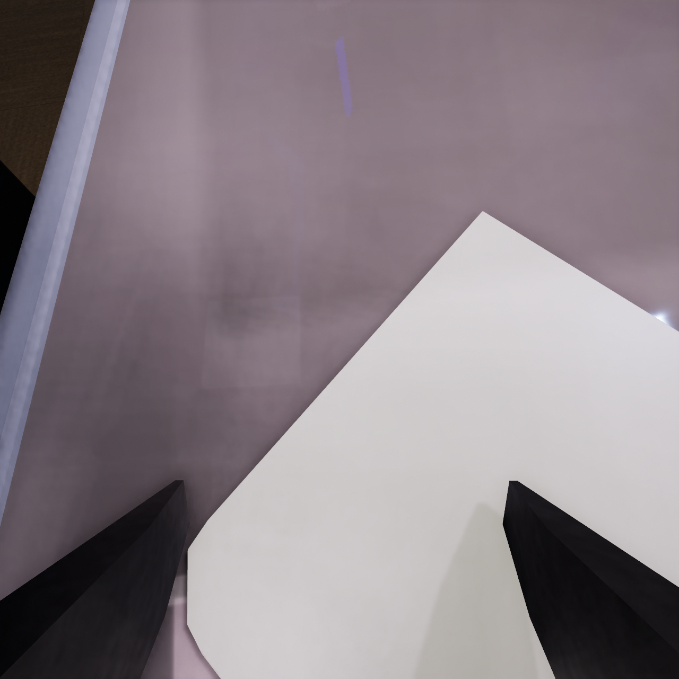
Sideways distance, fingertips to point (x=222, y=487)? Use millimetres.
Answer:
left by 26 mm
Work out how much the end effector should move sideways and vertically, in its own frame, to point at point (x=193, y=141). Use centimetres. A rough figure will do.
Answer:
left by 5 cm, then up by 7 cm
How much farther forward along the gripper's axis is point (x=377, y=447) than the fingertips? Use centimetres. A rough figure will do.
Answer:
approximately 1 cm
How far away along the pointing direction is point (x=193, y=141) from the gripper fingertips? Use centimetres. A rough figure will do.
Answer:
approximately 8 cm
